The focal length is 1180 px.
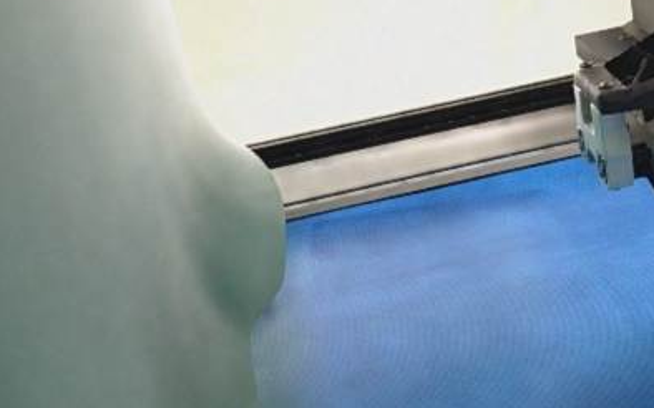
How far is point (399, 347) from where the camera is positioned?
0.610 m

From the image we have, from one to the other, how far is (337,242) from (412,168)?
0.466 ft

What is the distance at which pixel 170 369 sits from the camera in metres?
0.505

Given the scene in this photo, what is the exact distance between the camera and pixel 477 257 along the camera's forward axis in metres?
0.695

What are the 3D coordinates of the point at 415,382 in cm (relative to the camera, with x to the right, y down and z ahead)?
(4.3, 8.7, 57.2)

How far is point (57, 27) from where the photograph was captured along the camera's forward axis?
451 millimetres

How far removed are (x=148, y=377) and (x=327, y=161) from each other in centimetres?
48.5

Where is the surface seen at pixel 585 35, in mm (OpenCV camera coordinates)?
(217, -142, 985)

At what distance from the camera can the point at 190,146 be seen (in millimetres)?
772

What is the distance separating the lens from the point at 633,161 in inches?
16.66

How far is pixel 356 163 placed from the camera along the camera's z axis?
2.995 feet

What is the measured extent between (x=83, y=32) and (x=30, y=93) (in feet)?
0.421

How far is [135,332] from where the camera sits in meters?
0.459

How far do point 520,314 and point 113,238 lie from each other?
0.242 metres

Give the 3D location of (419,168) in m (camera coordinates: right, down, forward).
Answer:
(0.068, -0.026, 0.871)

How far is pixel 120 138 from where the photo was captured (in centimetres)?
53.3

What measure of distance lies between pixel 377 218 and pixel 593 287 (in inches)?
7.23

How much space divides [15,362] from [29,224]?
0.056m
